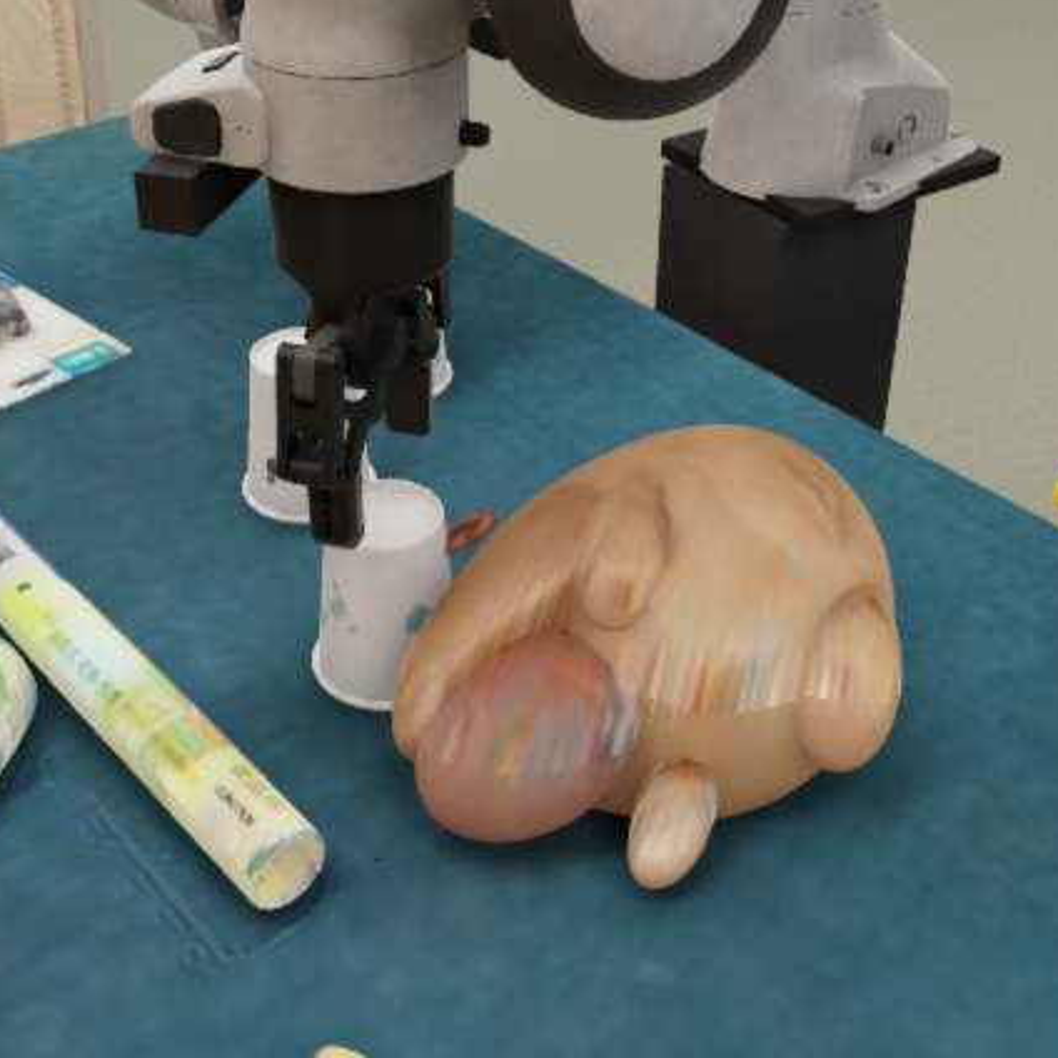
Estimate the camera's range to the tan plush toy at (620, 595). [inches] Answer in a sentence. The depth of the tan plush toy at (620, 595) is 26.9 in.
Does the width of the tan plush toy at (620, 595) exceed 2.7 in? Yes.
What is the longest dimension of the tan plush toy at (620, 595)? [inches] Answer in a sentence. The physical length of the tan plush toy at (620, 595) comes to roughly 9.3 in.
